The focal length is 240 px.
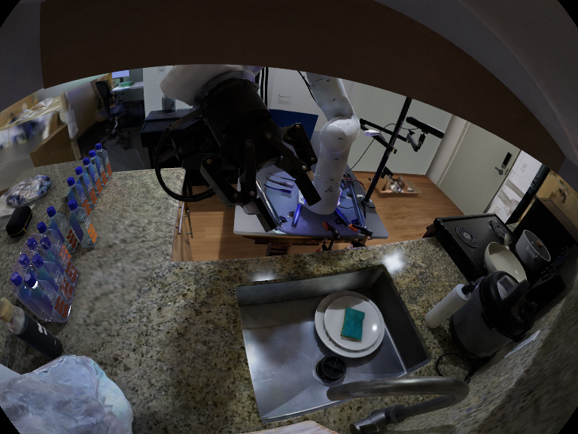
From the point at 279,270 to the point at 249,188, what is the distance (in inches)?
20.32

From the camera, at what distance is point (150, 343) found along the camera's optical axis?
0.472m

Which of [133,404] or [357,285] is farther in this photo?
[357,285]

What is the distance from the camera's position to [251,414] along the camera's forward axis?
1.311 ft

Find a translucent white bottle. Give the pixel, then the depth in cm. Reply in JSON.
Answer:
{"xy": [443, 310], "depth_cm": 57.1}

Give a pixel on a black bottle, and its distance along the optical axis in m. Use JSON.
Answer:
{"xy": [50, 340], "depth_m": 0.320}

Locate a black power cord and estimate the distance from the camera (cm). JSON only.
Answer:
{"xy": [478, 364], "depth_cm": 50.0}

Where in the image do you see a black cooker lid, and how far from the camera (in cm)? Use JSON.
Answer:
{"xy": [516, 305], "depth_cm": 42.9}

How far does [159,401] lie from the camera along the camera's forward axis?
0.370m

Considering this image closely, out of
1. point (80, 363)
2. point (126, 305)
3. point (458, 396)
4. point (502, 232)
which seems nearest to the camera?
point (458, 396)

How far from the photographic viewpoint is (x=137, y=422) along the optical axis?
31.2 cm

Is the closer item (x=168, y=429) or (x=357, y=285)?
(x=168, y=429)

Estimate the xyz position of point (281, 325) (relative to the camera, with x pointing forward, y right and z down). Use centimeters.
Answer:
(74.0, -2.6, 36.4)

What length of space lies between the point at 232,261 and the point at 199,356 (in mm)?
313

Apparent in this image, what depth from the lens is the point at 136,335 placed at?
1.556 ft

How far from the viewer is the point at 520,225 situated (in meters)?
1.100

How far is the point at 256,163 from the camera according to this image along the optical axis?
0.262 meters

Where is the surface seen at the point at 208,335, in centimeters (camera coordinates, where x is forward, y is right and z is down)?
(52.9, -20.5, 30.1)

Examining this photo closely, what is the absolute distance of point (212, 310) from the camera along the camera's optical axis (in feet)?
1.923

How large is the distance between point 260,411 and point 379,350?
450 millimetres

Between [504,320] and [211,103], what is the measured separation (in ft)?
2.663
